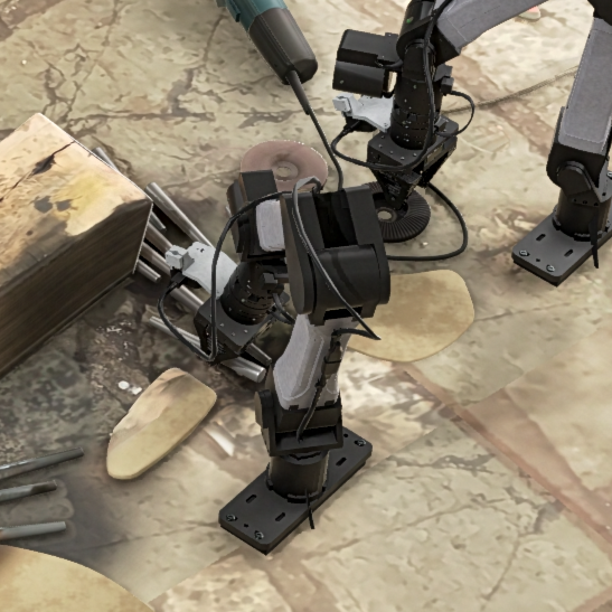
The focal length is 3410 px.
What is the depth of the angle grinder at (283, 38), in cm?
419.1
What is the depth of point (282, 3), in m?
4.258
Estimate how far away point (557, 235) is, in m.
4.036
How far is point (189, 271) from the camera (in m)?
3.800
